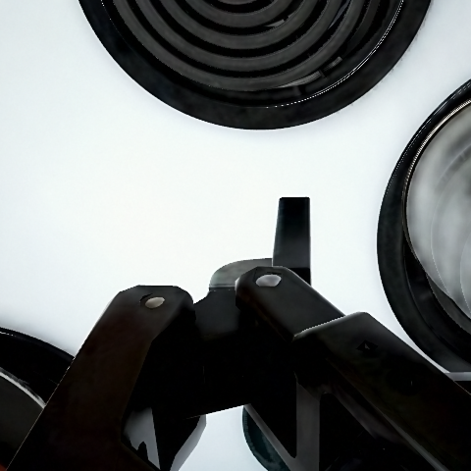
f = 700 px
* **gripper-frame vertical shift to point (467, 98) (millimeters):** 28 down
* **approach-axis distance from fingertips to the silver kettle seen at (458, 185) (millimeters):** 165
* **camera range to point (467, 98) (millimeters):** 382
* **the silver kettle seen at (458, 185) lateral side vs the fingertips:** right
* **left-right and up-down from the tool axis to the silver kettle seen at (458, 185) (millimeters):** 43 right, 58 down
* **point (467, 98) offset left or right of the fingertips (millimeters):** 56 right
